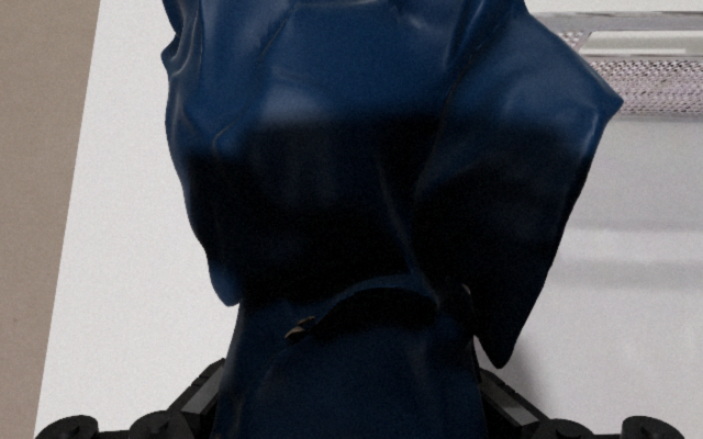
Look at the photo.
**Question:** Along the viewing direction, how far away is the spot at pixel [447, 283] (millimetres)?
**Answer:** Roughly 133 millimeters

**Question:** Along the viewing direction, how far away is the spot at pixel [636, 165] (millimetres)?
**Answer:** Roughly 384 millimeters

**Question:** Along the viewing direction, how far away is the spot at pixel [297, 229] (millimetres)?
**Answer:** Roughly 114 millimeters

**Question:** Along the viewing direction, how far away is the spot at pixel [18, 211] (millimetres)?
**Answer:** Roughly 1182 millimeters

